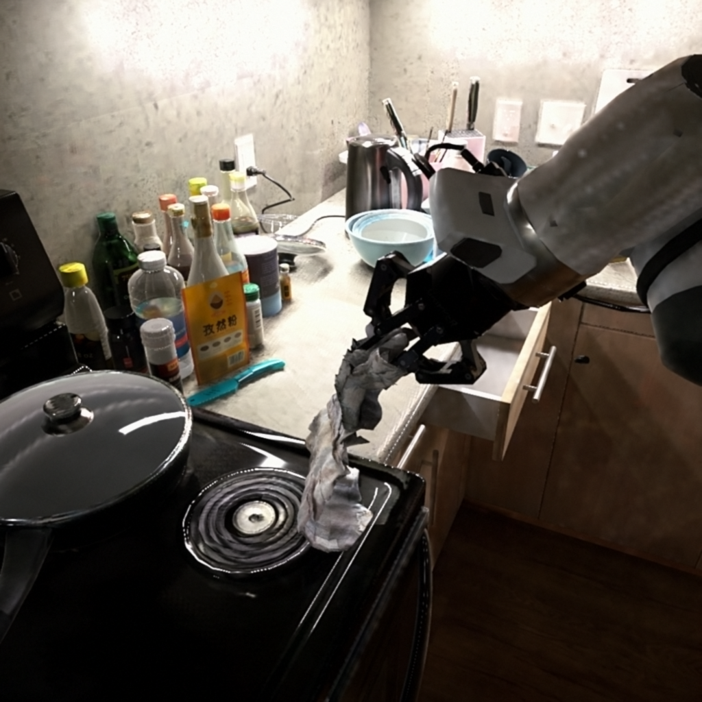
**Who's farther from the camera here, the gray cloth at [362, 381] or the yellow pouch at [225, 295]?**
The yellow pouch

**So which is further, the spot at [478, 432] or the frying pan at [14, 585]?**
The spot at [478, 432]

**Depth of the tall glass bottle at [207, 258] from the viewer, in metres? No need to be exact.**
0.99 m

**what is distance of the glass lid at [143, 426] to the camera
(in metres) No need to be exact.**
0.70 m

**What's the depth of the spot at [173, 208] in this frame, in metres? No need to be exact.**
1.04 m

